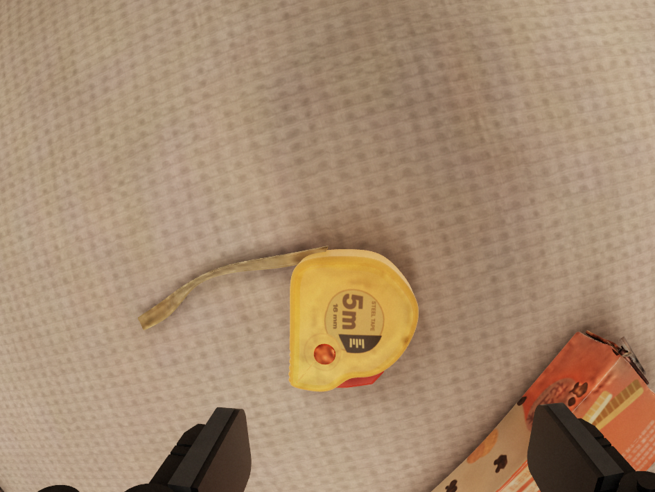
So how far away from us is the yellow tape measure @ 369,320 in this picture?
212 mm
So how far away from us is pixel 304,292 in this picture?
213 mm
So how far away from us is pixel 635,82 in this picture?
215 mm
